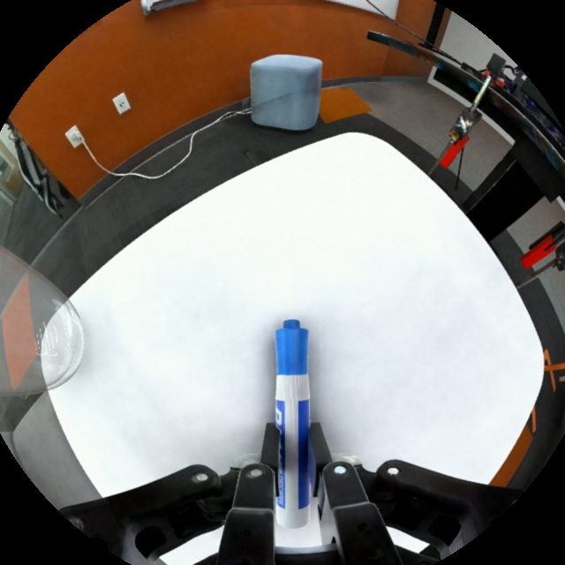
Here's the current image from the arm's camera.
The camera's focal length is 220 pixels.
> Which is the more distant of point x=124, y=201 and point x=488, y=367?
point x=124, y=201
> The blue pouf @ x=297, y=78 — depth? Measure in cm.
78.7
> closest to cam between point x=182, y=63 and point x=479, y=383?
point x=479, y=383
> Tell me the distance from the viewpoint to point x=137, y=96. Measure in cm.
70.8
> Determine whether point x=502, y=400 is located at a distance greater than 24 centimetres from the camera. Write 1 for yes and 0 for no.
0
> I need to know: is point x=159, y=252 over 8 centimetres from the camera? Write 1 for yes and 0 for no.
1
